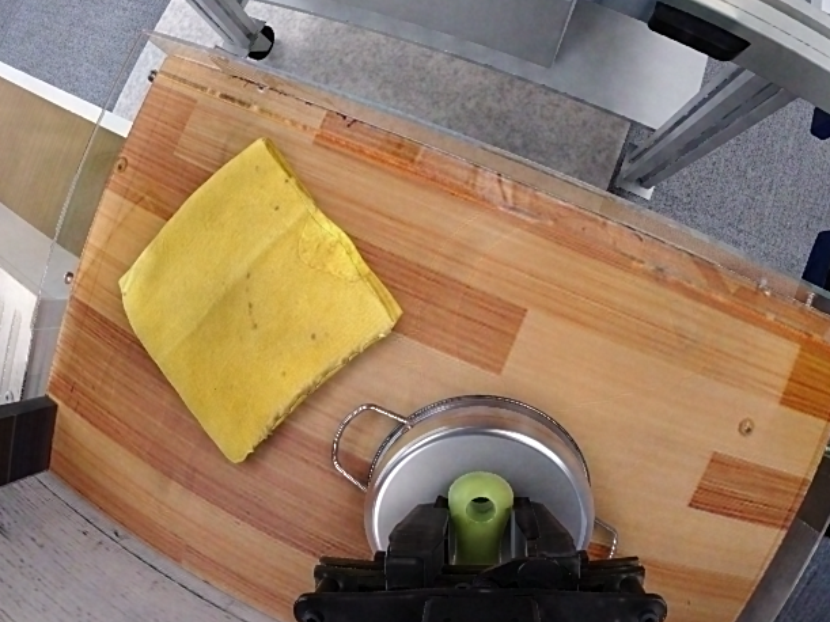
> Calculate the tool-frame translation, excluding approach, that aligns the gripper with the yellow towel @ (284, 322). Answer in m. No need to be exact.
left 0.09 meters and up 0.07 meters
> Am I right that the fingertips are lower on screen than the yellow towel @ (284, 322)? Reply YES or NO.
YES
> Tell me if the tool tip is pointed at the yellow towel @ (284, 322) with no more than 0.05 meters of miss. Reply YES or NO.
NO
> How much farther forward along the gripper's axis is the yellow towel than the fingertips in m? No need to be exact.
0.03 meters
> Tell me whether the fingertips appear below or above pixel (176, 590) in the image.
above
